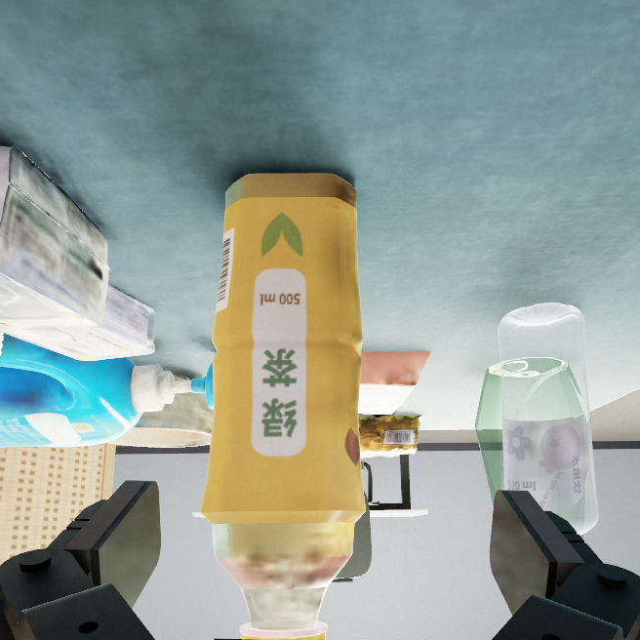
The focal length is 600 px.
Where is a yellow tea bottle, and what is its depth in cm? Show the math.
Pixel: (299, 398)
Opposite edges: (277, 173), (285, 638)
Size in pixels = √((285 - 277)² + (638 - 173)²) = 465 px
Physical size ≈ 17.9 cm
Depth = focal length · physical size / size in pixels = 600 · 17.9 / 465 = 23.1 cm
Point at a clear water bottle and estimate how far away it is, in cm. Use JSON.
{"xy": [551, 349], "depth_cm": 37.8}
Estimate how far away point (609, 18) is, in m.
0.174
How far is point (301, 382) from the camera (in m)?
0.220
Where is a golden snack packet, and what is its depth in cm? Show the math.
Pixel: (399, 430)
Opposite edges: (390, 415), (392, 456)
Size in pixels = √((392 - 390)² + (456 - 415)²) = 41 px
Physical size ≈ 5.5 cm
Depth = focal length · physical size / size in pixels = 600 · 5.5 / 41 = 80.5 cm
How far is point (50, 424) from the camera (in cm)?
44.4
